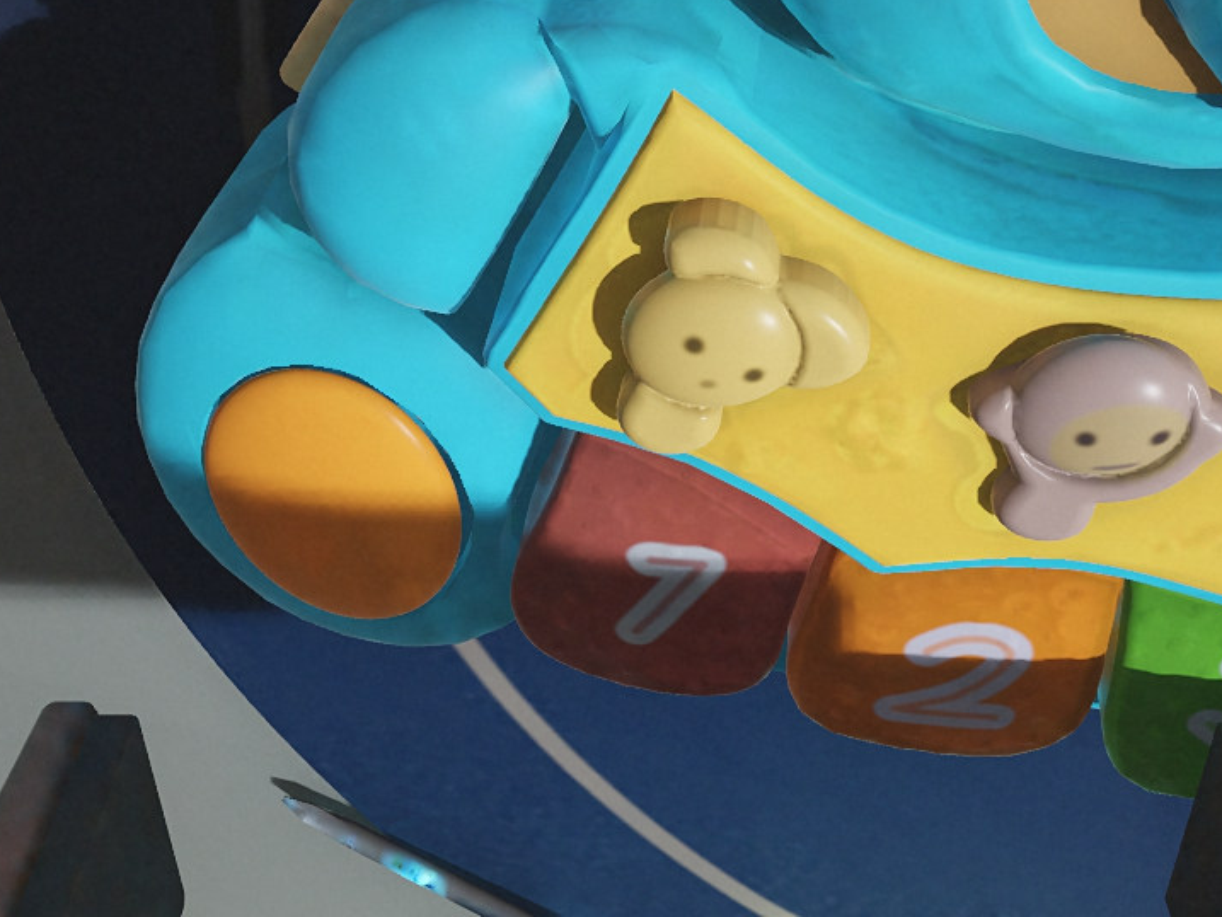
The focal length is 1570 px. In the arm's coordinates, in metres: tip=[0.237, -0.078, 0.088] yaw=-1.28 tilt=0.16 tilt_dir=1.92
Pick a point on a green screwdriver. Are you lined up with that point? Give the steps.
Green screwdriver: at (472, 892)
Where the gripper would land: (704, 639)
Offset right in the image ≈ -0.030 m
Offset up in the image ≈ -0.068 m
Image right, in the arm's axes = (cos(yaw), sin(yaw)) = (cos(-1.28), sin(-1.28)) = (0.287, -0.958)
Image up, in the arm's axes = (-sin(yaw), cos(yaw)) = (0.958, 0.287)
Move = offset right × image right + offset up × image up = -0.030 × (0.287, -0.958) + (-0.068) × (0.958, 0.287) = (-0.074, 0.009) m
Goal = tip + move = (0.237, -0.078) + (-0.074, 0.009) = (0.163, -0.069) m
Length of the move = √((-0.074)² + 0.009²) = 0.075 m
Lined up (within 0.02 m)? 0.075 ≥ 0.02, so no
